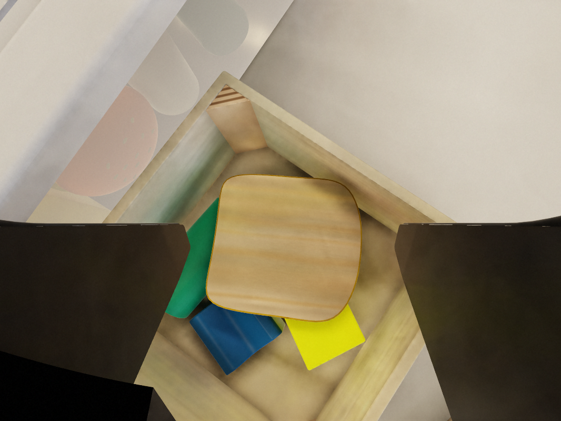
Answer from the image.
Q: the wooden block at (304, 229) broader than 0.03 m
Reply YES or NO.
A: YES
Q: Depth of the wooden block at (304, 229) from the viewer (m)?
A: 0.15 m
